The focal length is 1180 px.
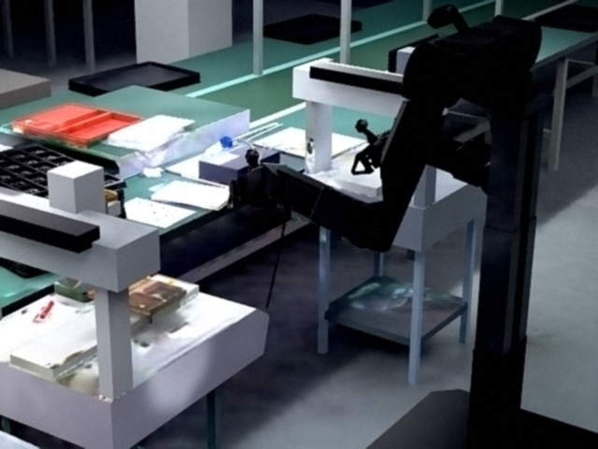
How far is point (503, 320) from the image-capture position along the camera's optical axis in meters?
2.83

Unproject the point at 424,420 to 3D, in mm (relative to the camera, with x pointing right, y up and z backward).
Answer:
(348, -543, -3260)

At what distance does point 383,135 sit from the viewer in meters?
3.23

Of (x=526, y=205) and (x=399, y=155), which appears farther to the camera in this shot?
(x=526, y=205)

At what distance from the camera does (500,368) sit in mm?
2876

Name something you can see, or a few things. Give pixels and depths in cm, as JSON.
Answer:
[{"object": "white board", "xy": [206, 195], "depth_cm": 366.4}, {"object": "red plastic tray", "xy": [64, 130], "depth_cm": 395.1}]

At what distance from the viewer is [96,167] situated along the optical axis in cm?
255.9

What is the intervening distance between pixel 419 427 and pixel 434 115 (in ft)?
3.42

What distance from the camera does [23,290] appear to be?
119.44 inches

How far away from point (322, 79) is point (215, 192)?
48.9cm

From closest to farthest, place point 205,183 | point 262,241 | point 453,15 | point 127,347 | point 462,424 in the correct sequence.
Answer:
point 127,347 < point 453,15 < point 462,424 < point 205,183 < point 262,241

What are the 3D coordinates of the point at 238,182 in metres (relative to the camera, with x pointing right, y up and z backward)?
(-0.145, 0.100, -2.827)

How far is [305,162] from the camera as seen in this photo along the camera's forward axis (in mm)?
3878

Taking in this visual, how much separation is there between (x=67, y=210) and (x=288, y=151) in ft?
5.39

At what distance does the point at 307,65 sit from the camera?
3.74 m

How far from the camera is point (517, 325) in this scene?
2.93 m

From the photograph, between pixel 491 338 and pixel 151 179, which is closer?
pixel 491 338

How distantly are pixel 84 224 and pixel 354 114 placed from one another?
231.3cm
